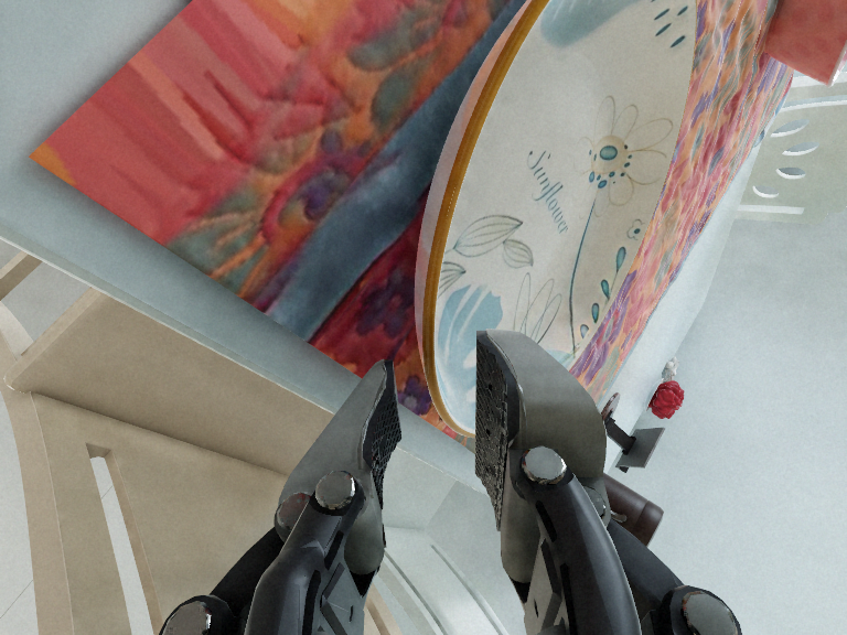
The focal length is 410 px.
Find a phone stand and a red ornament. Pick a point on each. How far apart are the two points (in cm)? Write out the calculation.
Phone stand: at (643, 441), depth ≈ 64.9 cm
Red ornament: at (667, 402), depth ≈ 106.4 cm
Gap in the image plane ≈ 28.6 cm
Depth gap = 106.4 − 64.9 = 41.5 cm
Distance = √(gap in the image plane² + depth gap²) = √(28.6² + 41.5²) = 50.4 cm
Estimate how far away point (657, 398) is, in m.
1.075
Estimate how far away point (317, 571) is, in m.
0.067
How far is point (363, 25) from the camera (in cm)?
10.4
